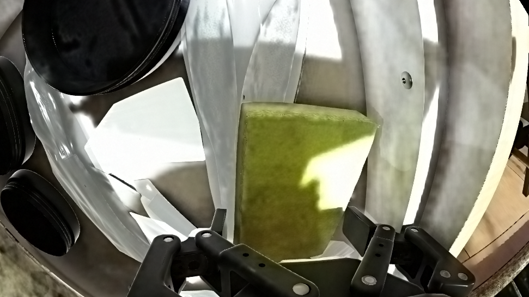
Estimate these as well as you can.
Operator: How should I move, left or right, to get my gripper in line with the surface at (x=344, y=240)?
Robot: right
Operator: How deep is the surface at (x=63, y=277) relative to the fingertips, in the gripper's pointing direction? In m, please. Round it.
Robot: approx. 0.04 m
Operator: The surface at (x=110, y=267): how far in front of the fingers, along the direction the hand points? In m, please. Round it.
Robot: approx. 0.03 m
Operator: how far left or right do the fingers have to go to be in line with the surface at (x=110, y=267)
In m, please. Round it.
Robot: 0.19 m left
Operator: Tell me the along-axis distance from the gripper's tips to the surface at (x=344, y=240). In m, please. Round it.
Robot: approx. 0.02 m
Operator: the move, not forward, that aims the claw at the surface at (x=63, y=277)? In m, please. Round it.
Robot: 0.32 m left / 0.15 m down
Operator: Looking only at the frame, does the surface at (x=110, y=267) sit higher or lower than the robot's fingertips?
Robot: lower
